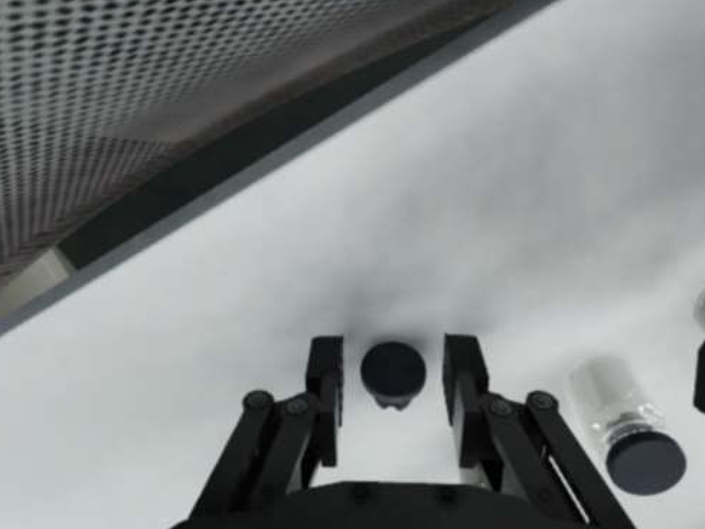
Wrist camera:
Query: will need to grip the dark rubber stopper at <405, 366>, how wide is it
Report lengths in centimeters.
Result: 1.9
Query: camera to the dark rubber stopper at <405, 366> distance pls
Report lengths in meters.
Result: 0.171
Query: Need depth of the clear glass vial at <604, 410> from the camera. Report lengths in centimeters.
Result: 16.0
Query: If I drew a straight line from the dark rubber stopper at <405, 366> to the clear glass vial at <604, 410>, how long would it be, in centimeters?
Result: 5.4
